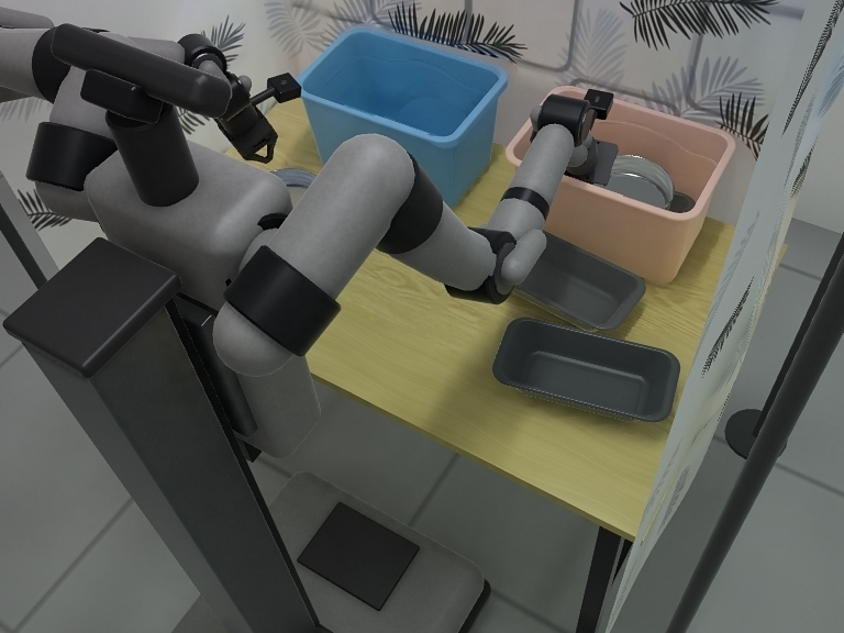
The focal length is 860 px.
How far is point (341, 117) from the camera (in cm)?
146.4
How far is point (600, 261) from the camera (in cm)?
135.9
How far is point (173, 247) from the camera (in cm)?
82.2
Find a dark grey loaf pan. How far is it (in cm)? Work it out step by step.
Location: (586, 361)
Endpoints: (497, 348), (675, 393)
Size in pixels = sqrt((675 - 497)**2 + (393 - 348)**2) = 184 px
True size ~ 25.7 cm
Depth = focal length * true size / size in pixels = 860 * 25.7 / 184 = 120.1 cm
